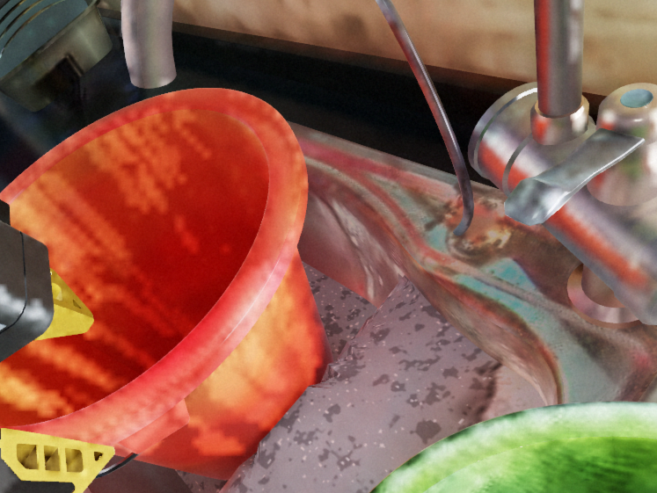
Now find how far the silver tap lever located at (587, 162) is from point (485, 427). -> 121 mm
What's the camera depth reading for the dish rack located at (39, 68)? -> 836 mm
So how far away from us is point (485, 427) in this picture? -> 229 mm
Would you say point (264, 416) or the silver tap lever located at (587, 162) is farther from the camera? -> Point (264, 416)
How far is the dish rack located at (39, 68) from point (193, 264)? -> 499 mm
distance camera point (543, 424) -> 222 mm
